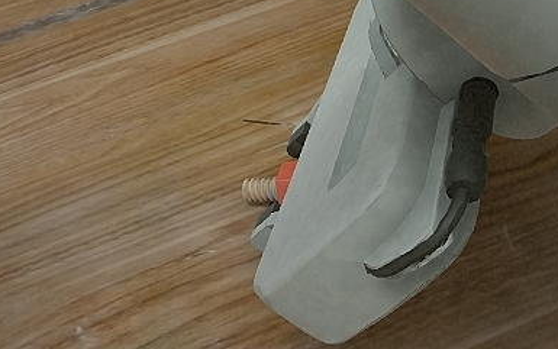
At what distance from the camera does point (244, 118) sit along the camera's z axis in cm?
42.0

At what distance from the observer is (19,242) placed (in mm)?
364

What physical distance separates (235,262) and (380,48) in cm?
12.7

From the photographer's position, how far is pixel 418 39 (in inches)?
9.43

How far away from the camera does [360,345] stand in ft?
0.999

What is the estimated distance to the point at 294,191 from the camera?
0.278m

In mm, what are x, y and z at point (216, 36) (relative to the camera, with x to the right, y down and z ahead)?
(-42, -92, 487)

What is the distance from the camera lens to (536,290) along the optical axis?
1.040 ft

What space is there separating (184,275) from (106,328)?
0.042 meters

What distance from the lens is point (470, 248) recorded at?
13.22 inches

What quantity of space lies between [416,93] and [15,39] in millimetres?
367

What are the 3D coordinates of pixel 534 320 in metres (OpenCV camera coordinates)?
(0.099, 0.057, 0.307)

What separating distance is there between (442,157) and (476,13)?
0.310 ft

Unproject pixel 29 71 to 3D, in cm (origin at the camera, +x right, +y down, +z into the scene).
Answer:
(-16.9, -7.0, 48.2)

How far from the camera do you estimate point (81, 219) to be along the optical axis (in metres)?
0.372

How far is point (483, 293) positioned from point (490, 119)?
0.115 meters

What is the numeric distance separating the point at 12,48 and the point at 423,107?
362mm

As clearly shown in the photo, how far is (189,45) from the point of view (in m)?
0.483
